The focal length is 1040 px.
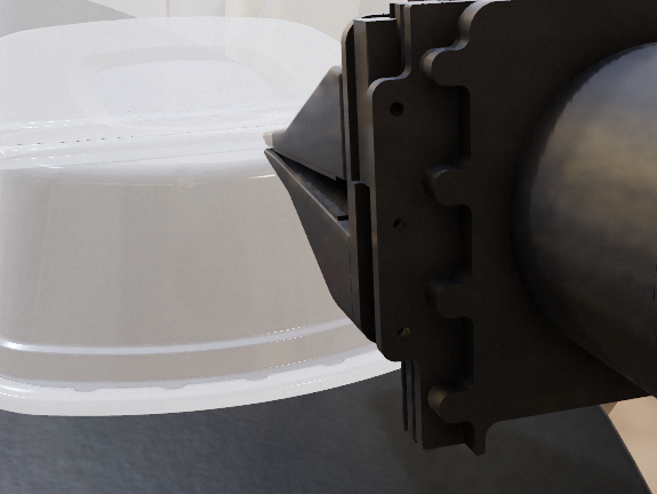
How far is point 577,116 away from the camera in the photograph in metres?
0.166

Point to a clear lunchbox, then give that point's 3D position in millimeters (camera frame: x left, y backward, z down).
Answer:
[213, 57], at (30, -267, -49)

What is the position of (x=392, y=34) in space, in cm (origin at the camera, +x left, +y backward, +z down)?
(-1.1, -17.7, -3.6)

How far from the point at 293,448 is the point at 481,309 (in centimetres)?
9.2

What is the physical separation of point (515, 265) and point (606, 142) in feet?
0.110

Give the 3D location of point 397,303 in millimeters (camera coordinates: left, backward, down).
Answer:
(-12, -183, 10)

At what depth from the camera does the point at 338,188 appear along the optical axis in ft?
0.734

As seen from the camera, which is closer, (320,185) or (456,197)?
(456,197)

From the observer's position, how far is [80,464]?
24.8cm

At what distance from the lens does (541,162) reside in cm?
16.9

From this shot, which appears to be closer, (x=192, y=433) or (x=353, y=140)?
(x=353, y=140)

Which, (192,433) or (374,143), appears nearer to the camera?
(374,143)

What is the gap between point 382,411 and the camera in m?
0.272

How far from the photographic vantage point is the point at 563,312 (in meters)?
0.168

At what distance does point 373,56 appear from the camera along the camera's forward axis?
0.177 meters

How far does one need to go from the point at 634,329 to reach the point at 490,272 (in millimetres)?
40

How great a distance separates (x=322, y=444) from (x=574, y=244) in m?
0.120

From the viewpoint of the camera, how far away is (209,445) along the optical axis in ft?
0.841
